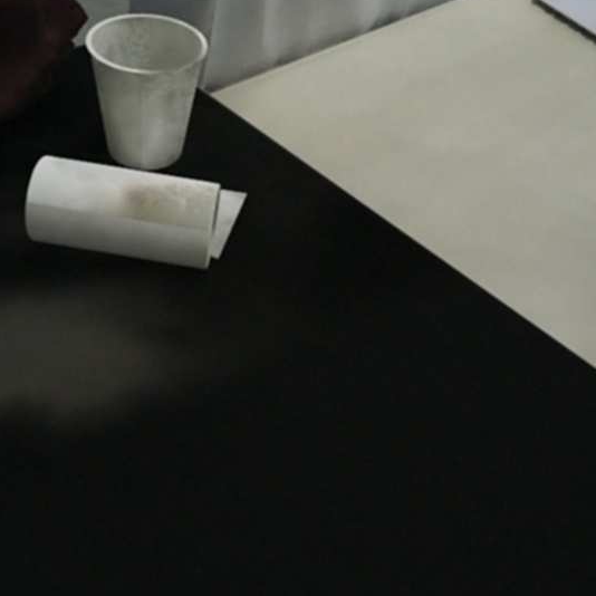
Measured end to end, the tissue roll at x=185, y=231 is approximately 5 inches.
The width across the tissue roll at x=185, y=231 works out to 2 inches.
The longest side of the disposable cup at x=140, y=77 is approximately 4 inches.
